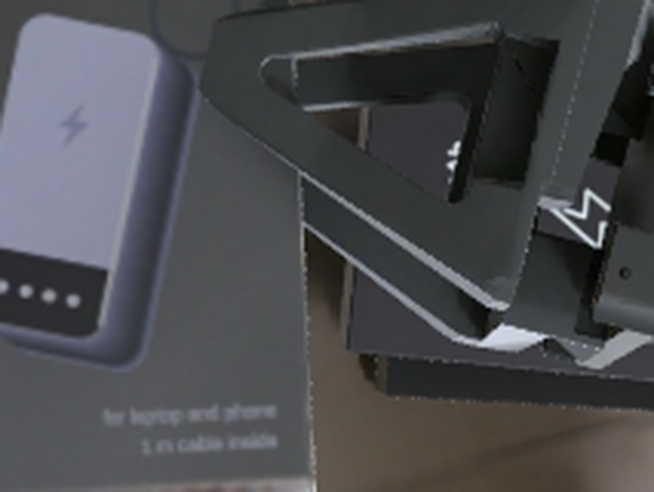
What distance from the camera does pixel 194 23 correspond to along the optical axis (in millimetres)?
632

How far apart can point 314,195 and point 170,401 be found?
90 millimetres

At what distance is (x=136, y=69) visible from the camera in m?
0.63

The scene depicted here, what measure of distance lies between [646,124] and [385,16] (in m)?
0.08

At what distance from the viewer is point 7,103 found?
629 mm

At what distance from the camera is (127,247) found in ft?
2.06

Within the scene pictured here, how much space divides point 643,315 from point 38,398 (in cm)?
11.8

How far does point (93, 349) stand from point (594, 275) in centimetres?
10.4

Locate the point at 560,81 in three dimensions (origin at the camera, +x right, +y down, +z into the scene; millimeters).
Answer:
(45, -32, 613)

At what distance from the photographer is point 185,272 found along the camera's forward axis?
2.056 feet

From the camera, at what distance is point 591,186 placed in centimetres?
103.8

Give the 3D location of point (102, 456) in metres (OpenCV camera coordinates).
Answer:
(-0.043, 0.041, 0.622)

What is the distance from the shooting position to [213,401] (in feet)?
2.05

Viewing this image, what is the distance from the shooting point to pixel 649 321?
61.5 centimetres

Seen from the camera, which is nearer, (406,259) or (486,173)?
(486,173)

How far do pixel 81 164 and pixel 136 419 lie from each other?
0.05 m

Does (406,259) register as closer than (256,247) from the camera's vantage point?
No

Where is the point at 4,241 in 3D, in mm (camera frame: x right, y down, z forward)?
(-62, -1, 626)

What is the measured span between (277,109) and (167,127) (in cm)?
2.2

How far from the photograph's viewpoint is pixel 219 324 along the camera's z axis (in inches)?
24.63
